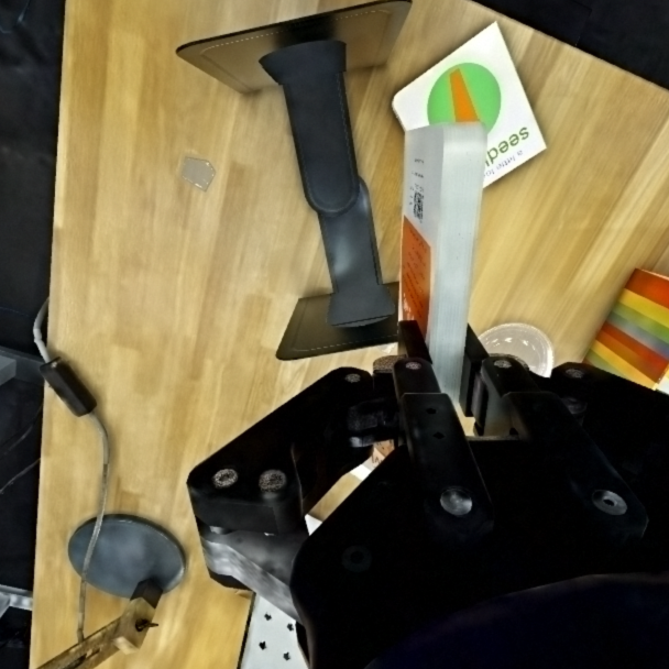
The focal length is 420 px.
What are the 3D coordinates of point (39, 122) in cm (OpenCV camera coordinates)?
(-70.0, -50.1, 104.1)

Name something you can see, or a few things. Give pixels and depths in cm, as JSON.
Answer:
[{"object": "lamp cable", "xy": [100, 514], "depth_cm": 49.1}, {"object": "white book", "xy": [441, 217], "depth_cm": 12.3}, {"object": "desk lamp", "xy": [142, 551], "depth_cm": 53.7}, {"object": "black bookend", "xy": [330, 156], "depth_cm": 36.2}]

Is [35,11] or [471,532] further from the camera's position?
[35,11]

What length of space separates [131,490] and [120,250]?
29.5 centimetres

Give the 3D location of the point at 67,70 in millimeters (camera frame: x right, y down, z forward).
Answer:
(-211, -208, 348)

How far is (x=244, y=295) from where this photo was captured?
1.361 ft

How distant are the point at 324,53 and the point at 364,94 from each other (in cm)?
4.2

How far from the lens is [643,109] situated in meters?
0.346

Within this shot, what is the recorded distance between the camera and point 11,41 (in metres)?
0.980

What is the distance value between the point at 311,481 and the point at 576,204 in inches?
14.93

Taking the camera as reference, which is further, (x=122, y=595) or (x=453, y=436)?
(x=122, y=595)

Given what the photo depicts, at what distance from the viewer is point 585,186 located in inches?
14.53

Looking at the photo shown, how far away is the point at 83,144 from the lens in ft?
1.207

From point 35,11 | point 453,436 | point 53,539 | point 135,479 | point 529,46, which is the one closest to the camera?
point 453,436

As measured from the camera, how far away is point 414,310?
0.567 feet

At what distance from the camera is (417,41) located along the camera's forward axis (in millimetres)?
333

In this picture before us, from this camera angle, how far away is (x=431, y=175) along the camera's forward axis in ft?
0.437

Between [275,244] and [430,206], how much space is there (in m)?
0.277
